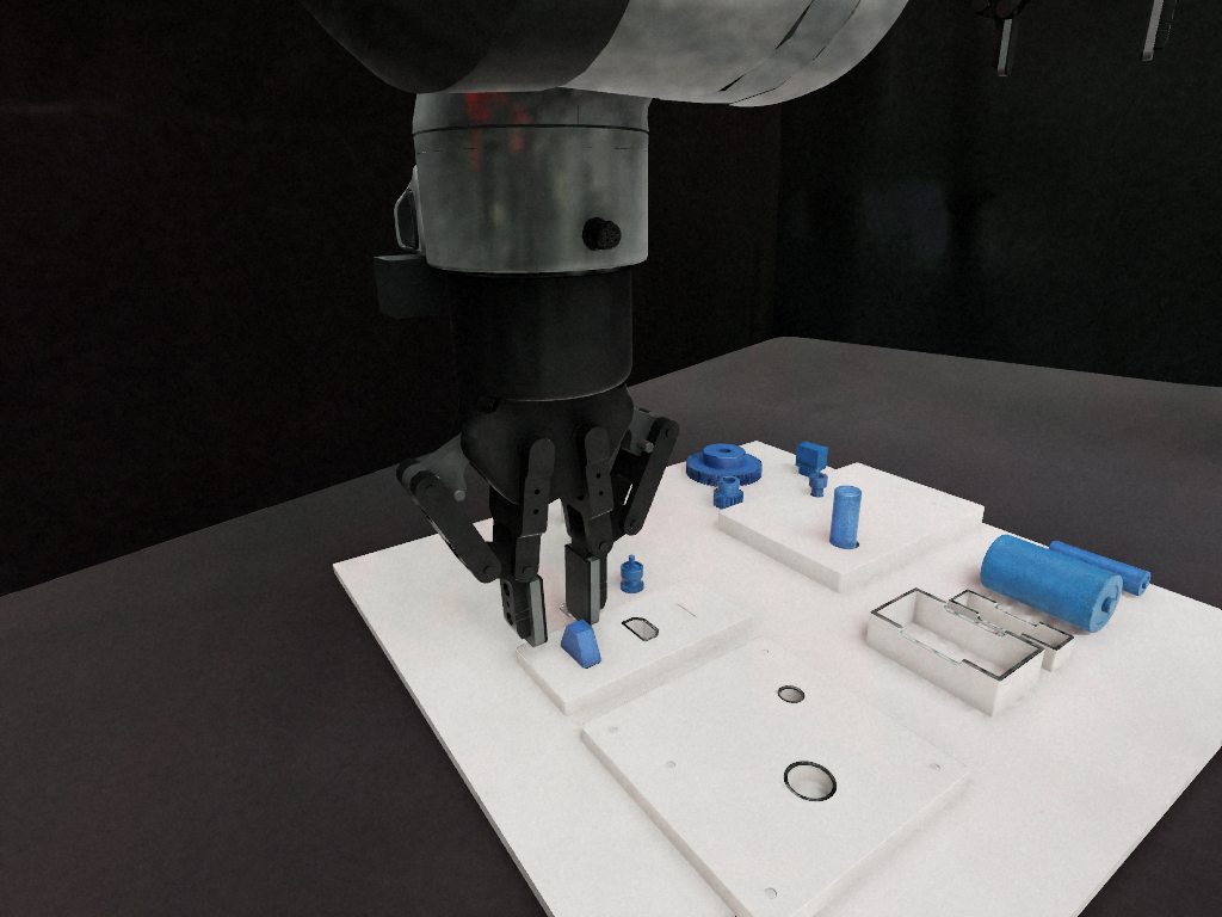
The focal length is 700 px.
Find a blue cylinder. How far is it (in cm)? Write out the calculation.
Location: (845, 500)
Endpoints: (841, 549), (848, 486)
Size in the image = sqrt((848 - 841)**2 + (549 - 486)**2) = 63 px
Physical size ~ 3.9 cm
Depth = focal length * physical size / size in the image = 700 * 3.9 / 63 = 43.3 cm
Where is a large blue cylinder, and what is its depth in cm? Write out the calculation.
Location: (1066, 601)
Endpoints: (1039, 611), (1060, 554)
Size in the image = sqrt((1060 - 1039)**2 + (611 - 554)**2) = 61 px
Physical size ~ 3.3 cm
Depth = focal length * physical size / size in the image = 700 * 3.3 / 61 = 37.9 cm
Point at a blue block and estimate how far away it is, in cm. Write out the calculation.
Location: (582, 635)
Endpoints: (572, 623), (587, 667)
Size in the image = sqrt((587 - 572)**2 + (667 - 623)**2) = 46 px
Physical size ~ 2.2 cm
Depth = focal length * physical size / size in the image = 700 * 2.2 / 46 = 33.5 cm
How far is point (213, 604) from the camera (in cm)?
42.0
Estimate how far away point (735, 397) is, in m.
0.812
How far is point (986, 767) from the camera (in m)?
0.281
